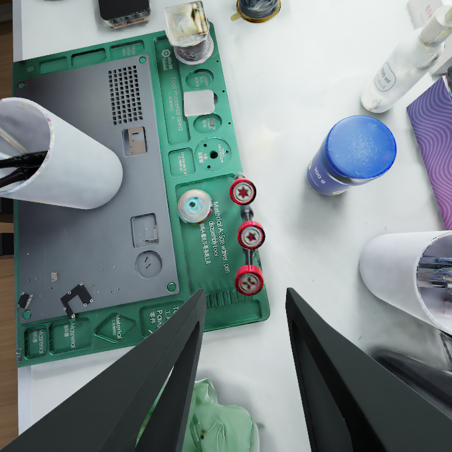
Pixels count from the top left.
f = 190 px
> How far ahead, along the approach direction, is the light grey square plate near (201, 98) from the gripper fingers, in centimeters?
21.0
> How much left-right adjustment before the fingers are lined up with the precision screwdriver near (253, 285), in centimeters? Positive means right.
0.5
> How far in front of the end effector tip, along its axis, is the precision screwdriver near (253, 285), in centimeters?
1.7
